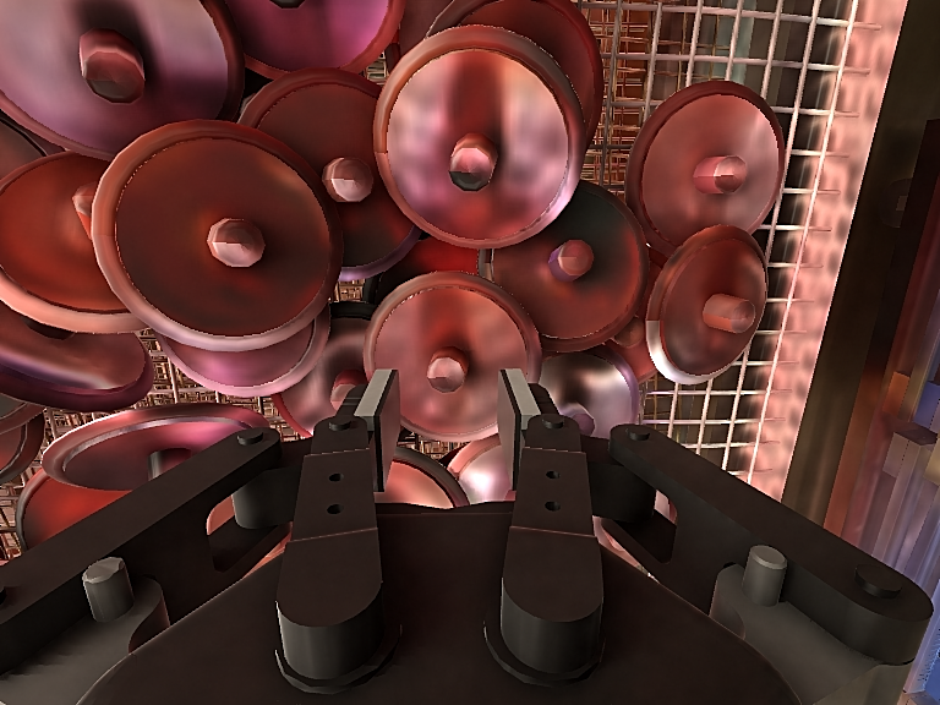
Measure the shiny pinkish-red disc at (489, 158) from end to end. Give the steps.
Physical size ~ 6.9 cm
Edge pixels: (429, 36), (529, 237)
Size in the image = sqrt((529 - 429)**2 + (237 - 36)**2) = 225 px
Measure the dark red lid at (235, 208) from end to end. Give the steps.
Physical size ~ 6.9 cm
Edge pixels: (150, 327), (283, 144)
Size in the image = sqrt((283 - 150)**2 + (327 - 144)**2) = 226 px
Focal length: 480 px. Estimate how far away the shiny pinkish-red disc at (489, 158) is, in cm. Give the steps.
Distance = focal length * physical size / size in the image = 480 * 6.9 / 225 = 14.7 cm
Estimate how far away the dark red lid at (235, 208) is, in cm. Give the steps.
Distance = focal length * physical size / size in the image = 480 * 6.9 / 226 = 14.7 cm
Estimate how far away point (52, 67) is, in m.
0.13
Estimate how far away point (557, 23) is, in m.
0.16
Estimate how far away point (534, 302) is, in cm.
19.2
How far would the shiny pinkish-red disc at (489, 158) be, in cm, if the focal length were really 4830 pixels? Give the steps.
Distance = focal length * physical size / size in the image = 4830 * 6.9 / 225 = 148.1 cm
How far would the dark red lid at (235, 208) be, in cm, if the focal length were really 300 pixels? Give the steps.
Distance = focal length * physical size / size in the image = 300 * 6.9 / 226 = 9.2 cm
